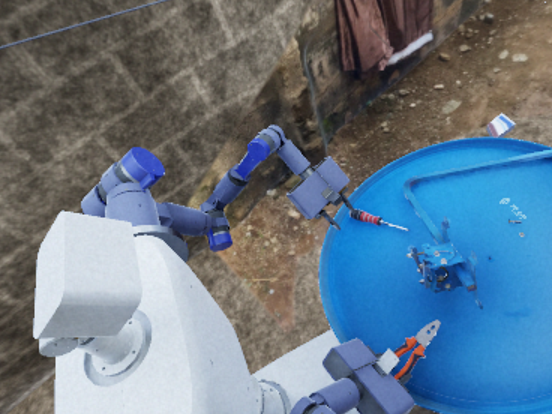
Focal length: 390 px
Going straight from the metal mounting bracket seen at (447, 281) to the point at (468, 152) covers 475 mm.
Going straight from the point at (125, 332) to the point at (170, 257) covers 116 mm.
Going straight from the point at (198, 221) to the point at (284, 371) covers 757 mm.
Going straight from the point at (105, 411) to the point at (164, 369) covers 74 mm.
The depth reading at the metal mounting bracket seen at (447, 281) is 857 mm.
